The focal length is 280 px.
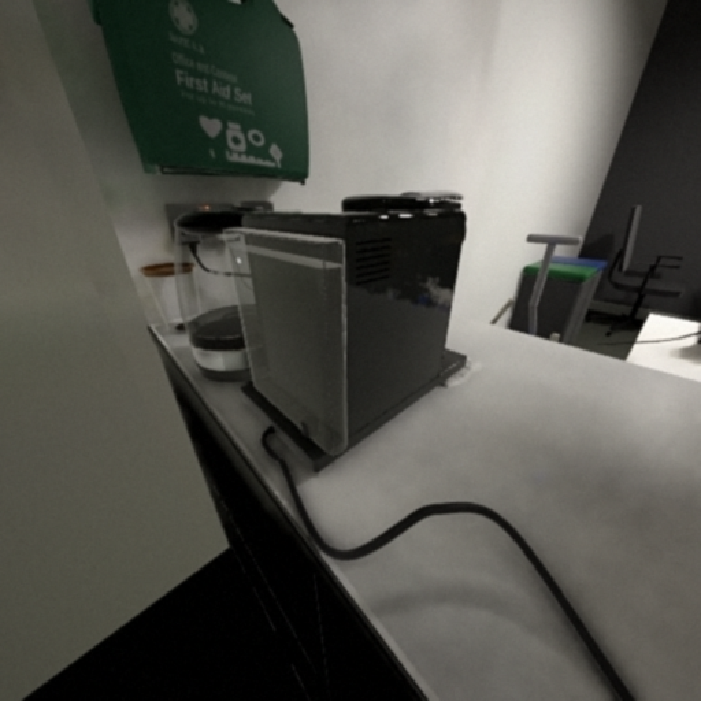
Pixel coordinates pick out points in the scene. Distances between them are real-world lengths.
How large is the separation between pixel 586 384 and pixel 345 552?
1.444ft

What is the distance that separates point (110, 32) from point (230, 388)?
0.532 m

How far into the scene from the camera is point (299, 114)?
0.602 metres

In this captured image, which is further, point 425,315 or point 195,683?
point 195,683

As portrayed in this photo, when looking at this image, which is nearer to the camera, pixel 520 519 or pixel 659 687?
pixel 659 687

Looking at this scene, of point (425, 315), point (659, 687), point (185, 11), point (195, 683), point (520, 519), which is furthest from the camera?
point (195, 683)

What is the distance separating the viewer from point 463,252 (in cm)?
148.2

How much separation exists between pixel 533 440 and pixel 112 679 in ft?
4.097

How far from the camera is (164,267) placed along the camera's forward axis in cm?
60.5

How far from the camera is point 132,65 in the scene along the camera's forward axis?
41.6 cm

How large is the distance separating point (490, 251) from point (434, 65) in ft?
3.314

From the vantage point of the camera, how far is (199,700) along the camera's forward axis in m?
0.735

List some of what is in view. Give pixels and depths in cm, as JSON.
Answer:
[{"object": "glass container", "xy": [217, 375], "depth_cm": 43.1}, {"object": "water tank", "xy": [292, 345], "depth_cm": 26.2}, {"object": "black coffee machine", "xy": [379, 278], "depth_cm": 25.1}]

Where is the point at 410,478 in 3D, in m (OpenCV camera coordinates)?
(0.060, 0.129, 0.284)

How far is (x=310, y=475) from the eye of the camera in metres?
0.288

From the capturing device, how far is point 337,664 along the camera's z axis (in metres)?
0.305

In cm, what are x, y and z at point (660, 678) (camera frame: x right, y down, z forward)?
(18.0, 19.0, 16.4)

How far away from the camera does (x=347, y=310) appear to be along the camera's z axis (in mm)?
236
